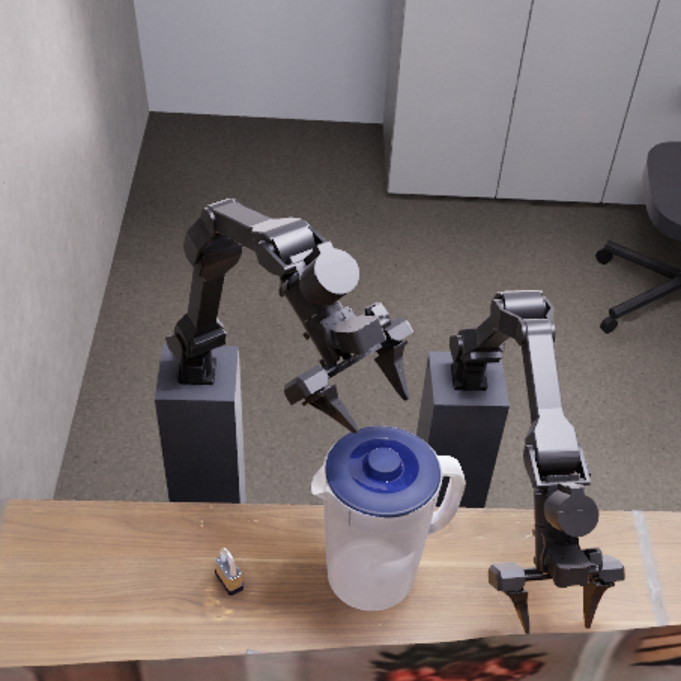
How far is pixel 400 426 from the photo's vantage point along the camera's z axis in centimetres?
292.5

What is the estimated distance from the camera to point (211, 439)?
1.86 meters

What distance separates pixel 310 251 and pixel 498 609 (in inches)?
24.93

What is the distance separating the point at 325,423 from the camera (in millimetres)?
2922

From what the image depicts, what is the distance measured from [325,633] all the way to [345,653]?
965 mm

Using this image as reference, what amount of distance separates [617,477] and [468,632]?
4.866ft

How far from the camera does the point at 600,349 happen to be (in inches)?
126.19

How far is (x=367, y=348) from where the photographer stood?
1.24 meters

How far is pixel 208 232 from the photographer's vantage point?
4.806 ft

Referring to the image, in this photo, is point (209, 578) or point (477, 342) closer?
point (209, 578)

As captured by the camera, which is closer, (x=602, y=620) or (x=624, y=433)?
(x=602, y=620)

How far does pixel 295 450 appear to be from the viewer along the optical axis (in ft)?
9.32

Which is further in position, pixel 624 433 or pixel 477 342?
pixel 624 433

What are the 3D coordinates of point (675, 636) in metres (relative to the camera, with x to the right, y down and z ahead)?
(0.192, 0.169, 0.546)

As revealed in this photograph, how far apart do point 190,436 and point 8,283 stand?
748 millimetres

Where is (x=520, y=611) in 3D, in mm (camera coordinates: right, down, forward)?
(253, 379, 1357)

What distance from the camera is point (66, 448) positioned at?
2812 millimetres
